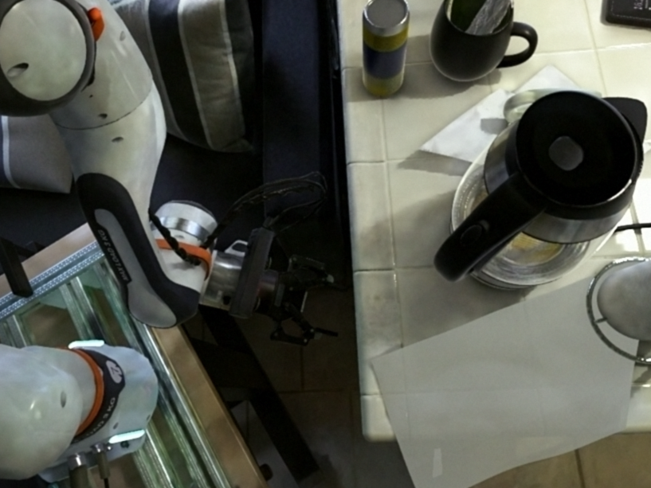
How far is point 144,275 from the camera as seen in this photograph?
0.61 meters

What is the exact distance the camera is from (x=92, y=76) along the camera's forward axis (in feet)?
1.47

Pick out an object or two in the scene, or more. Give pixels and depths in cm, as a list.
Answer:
- glass electric kettle (538, 164): 42.8 cm
- yellow blue cylinder (386, 38): 61.5 cm
- white paper towel roll (641, 310): 55.1 cm
- crumpled plastic wrapper (487, 19): 62.3 cm
- white paper sheet (455, 388): 62.0 cm

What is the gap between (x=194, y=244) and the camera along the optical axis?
68.9 centimetres

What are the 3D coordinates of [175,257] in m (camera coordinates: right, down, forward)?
(-0.194, 0.017, 0.664)

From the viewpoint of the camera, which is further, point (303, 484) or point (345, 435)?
point (345, 435)

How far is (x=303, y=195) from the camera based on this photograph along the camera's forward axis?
41.83 inches

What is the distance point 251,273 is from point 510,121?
40.8 cm

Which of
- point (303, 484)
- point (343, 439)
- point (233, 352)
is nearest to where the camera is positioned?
point (233, 352)

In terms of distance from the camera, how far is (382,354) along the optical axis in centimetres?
63.9

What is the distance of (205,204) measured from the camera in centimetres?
126.8

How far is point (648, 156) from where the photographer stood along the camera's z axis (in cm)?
68.6

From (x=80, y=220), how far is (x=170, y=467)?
72.4 cm

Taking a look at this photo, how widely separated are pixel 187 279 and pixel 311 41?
73.2cm

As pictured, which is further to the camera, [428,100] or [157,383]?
[157,383]

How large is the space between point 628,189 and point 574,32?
42.8cm

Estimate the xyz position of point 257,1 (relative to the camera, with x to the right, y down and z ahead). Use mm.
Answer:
(-192, -688, 1442)

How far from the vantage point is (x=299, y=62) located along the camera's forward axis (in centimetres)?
115.6
